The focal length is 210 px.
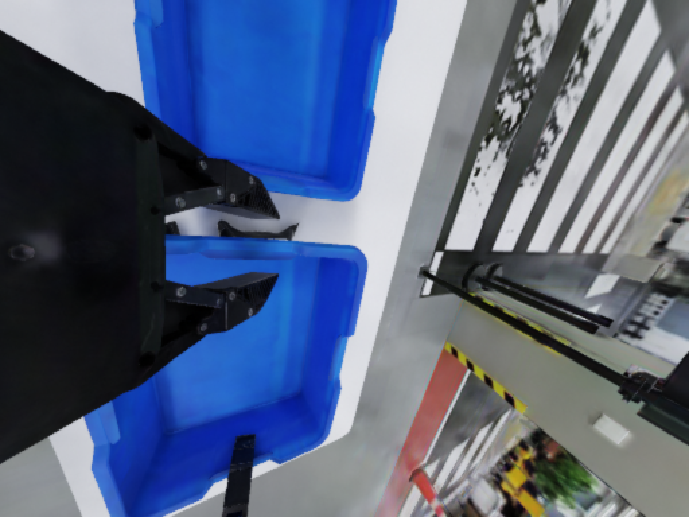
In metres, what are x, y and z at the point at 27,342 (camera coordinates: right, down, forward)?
(-0.062, 0.016, 0.042)

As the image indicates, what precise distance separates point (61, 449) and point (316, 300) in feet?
1.538

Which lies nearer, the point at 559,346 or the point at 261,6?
the point at 261,6

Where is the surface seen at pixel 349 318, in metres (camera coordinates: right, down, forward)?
(0.006, 0.072, 0.253)

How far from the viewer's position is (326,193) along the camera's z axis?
0.290m

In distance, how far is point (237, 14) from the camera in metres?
0.244

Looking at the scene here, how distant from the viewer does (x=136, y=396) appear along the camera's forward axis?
8.64 inches

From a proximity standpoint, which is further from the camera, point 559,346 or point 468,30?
point 468,30

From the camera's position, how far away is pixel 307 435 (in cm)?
32.1

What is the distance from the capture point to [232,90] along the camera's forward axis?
0.873 ft

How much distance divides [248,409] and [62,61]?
461mm

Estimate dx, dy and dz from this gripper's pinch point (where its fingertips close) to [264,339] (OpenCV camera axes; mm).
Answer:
(-43, 126, 108)

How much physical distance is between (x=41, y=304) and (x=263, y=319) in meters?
0.259

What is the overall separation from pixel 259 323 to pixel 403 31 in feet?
1.611

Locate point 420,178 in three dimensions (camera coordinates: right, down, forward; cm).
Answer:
(50.2, -52.9, 140.0)

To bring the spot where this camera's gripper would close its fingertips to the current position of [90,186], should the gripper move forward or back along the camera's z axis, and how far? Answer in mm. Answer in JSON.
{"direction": "back", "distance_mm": 141}

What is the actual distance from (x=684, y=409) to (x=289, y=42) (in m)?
1.578

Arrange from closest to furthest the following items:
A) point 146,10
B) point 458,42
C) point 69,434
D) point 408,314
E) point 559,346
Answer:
point 146,10 → point 69,434 → point 559,346 → point 458,42 → point 408,314

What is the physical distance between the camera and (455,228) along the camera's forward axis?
1.752 m

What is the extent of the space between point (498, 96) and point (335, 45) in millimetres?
1750

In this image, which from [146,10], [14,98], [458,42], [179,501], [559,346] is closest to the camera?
[14,98]

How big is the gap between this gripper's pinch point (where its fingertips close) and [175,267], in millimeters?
111

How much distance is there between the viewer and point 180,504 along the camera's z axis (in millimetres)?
238

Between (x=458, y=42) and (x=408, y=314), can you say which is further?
(x=408, y=314)

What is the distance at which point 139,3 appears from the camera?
0.566ft

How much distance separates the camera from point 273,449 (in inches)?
11.77

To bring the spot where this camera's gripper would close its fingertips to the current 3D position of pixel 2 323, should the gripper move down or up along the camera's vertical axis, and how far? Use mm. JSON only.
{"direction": "down", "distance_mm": 23}
